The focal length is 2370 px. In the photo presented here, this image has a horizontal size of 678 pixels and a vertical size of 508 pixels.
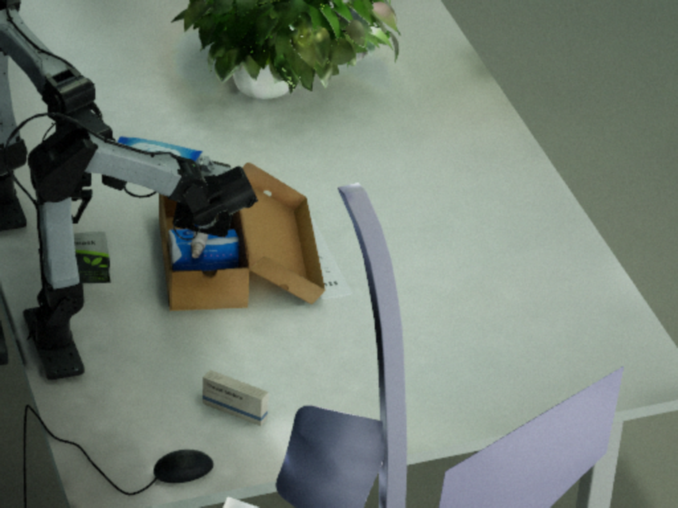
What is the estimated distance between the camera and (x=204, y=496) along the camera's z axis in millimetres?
4008

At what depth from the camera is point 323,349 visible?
4.333 meters

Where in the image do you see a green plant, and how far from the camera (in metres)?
(242,28), 4.786 metres

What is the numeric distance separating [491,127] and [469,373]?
81.2 centimetres

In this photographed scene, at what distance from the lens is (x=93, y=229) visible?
459.4cm

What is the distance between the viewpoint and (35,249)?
178.49 inches

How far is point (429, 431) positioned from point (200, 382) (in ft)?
1.386

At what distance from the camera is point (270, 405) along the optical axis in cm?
420.1

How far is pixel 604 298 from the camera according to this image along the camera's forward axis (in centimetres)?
449.8

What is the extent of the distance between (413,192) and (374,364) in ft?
1.814

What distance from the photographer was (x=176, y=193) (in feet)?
13.611

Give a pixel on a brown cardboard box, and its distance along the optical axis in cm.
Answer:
(282, 252), 450.5 cm

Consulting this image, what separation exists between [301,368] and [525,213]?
671 mm

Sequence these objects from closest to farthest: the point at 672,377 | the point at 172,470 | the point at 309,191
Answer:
the point at 172,470, the point at 672,377, the point at 309,191

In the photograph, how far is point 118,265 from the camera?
4.507m

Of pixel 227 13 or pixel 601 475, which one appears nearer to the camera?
pixel 601 475

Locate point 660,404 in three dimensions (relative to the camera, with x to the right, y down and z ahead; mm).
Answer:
(577, 270, 4259)

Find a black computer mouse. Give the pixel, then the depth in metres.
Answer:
(175, 467), 4.016 metres

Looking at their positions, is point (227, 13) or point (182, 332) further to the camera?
point (227, 13)

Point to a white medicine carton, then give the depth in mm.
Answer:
(253, 404), 4132 mm

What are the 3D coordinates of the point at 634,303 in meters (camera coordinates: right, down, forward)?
(0.561, 0.094, 4.489)
